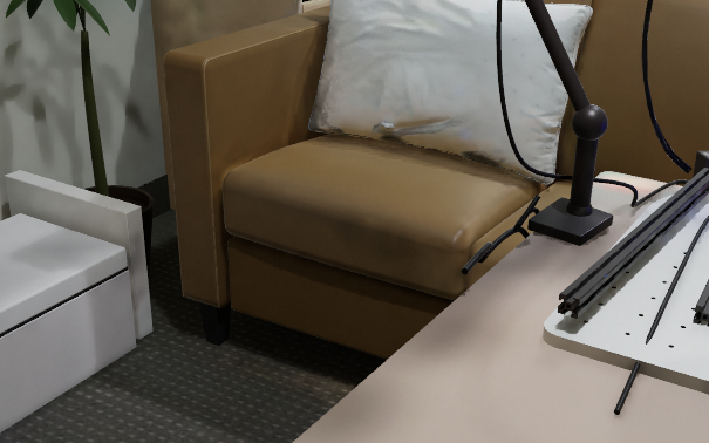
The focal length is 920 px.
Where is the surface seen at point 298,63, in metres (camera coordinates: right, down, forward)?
(-0.128, -0.363, 2.154)

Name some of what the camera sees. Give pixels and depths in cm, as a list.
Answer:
- white lidded box [58, 336]: 196.9 cm

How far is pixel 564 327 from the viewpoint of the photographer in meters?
0.816

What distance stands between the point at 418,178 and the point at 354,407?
1.216m

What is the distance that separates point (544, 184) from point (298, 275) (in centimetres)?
57.4

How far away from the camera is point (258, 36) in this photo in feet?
6.744

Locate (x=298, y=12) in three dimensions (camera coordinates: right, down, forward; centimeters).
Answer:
(-14.0, -53.0, 237.0)

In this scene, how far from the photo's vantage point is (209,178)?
197.4 centimetres

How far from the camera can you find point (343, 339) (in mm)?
1960

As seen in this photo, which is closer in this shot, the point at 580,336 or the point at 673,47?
the point at 580,336

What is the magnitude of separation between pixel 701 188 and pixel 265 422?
115.8 cm

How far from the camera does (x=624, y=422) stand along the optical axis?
705 mm

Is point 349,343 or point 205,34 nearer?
point 349,343

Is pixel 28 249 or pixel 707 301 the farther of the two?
pixel 28 249

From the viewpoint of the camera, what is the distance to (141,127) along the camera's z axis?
2.727 m

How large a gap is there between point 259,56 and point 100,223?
0.529m

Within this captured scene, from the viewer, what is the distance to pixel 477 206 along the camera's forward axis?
1818mm

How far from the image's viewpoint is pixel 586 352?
2.597ft
